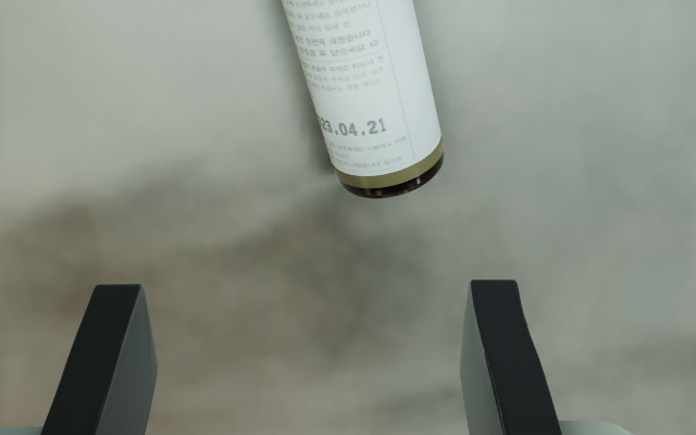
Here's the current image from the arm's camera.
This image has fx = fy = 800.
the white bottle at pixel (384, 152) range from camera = 158 millimetres.
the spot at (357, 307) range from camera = 212 millimetres.
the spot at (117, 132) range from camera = 182 millimetres.
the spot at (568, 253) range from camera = 202 millimetres.
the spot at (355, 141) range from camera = 157 millimetres.
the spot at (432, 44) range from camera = 171 millimetres.
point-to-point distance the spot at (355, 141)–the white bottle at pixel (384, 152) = 6 millimetres.
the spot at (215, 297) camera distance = 210 millimetres.
